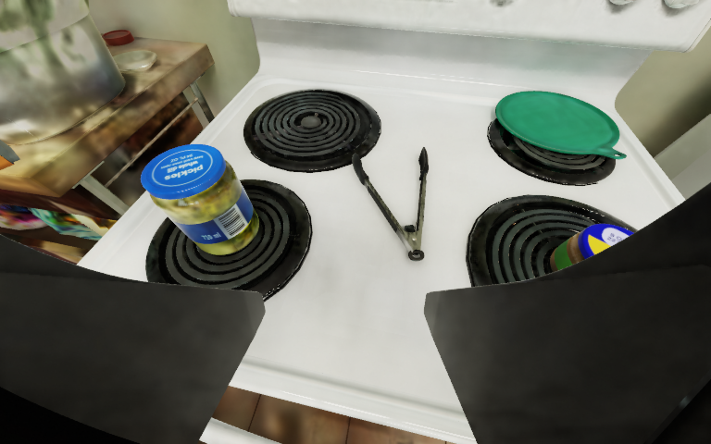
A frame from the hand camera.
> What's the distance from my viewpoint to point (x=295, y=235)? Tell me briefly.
The camera is 11.6 inches from point (x=295, y=235).
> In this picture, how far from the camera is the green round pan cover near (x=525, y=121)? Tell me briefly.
That's 16.8 inches.
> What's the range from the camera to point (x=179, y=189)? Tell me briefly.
It's 7.5 inches away.
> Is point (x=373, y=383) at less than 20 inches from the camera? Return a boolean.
true
